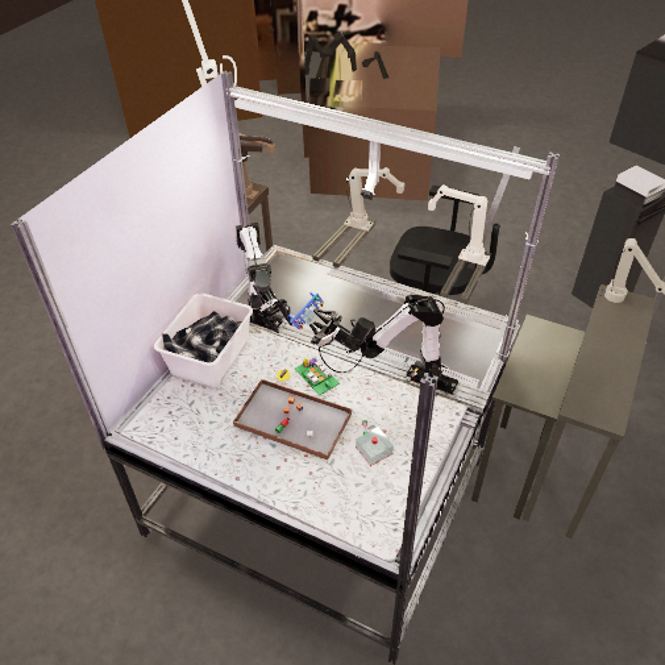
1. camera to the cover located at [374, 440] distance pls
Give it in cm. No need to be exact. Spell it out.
Two hundred thirty-nine centimetres.
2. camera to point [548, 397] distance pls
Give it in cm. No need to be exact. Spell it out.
Two hundred sixty centimetres.
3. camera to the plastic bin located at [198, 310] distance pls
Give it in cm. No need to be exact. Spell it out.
Two hundred eighty-three centimetres.
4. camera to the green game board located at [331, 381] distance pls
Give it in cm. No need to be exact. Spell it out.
Two hundred sixty-seven centimetres.
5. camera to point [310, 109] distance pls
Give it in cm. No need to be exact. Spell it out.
Two hundred thirty-nine centimetres.
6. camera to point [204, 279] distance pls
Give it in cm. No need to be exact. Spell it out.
Two hundred eighty-four centimetres.
